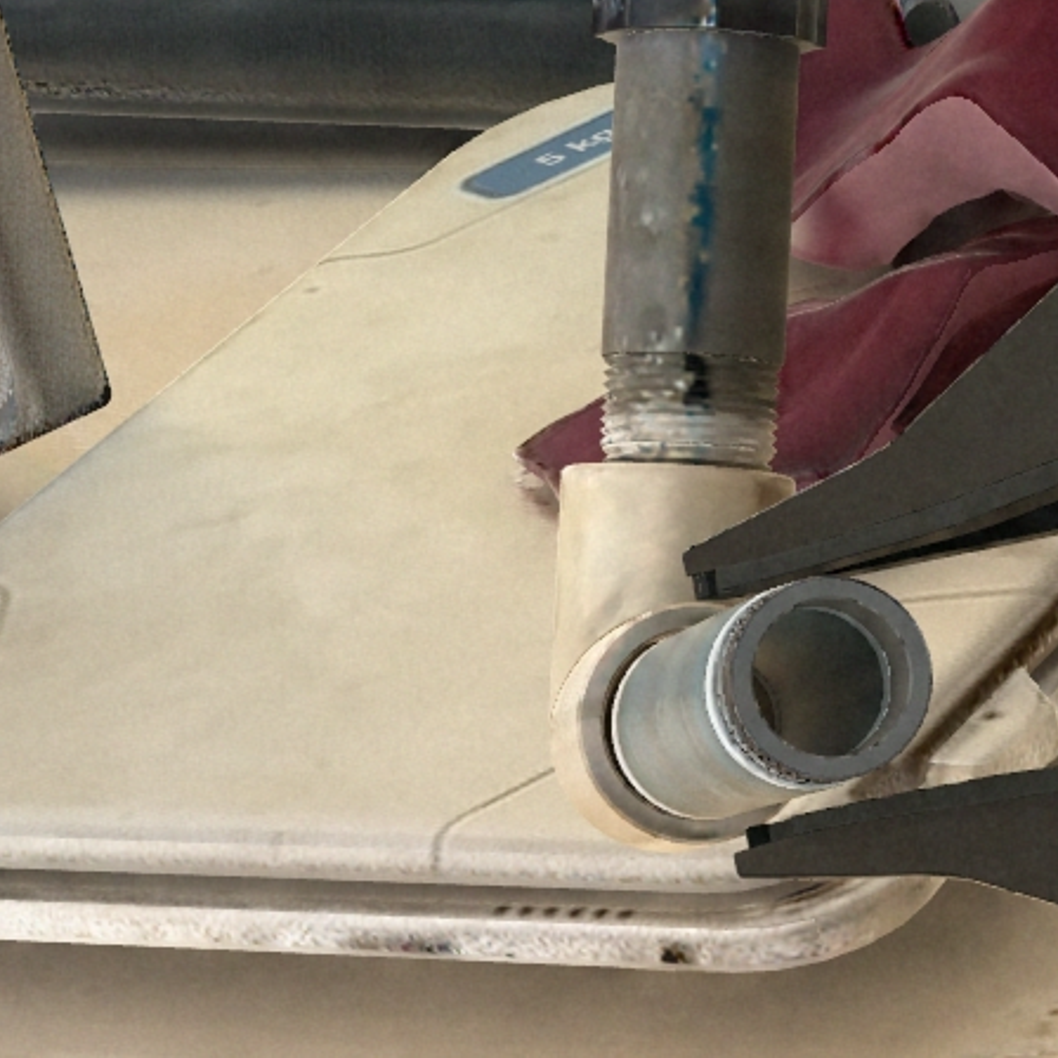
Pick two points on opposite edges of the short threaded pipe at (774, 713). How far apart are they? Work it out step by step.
True span ≈ 2.1 cm
Edges: (727, 609), (810, 792)
Apparent span = √((810 - 727)² + (792 - 609)²) = 201 px
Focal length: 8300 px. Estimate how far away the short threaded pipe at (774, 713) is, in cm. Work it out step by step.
Depth = focal length · true span / apparent span = 8300 · 2.1 / 201 = 86.7 cm
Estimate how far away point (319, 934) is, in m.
1.16
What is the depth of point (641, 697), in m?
0.90
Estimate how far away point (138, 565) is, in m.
1.26
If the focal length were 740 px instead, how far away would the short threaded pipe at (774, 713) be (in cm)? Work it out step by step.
Depth = focal length · true span / apparent span = 740 · 2.1 / 201 = 7.7 cm
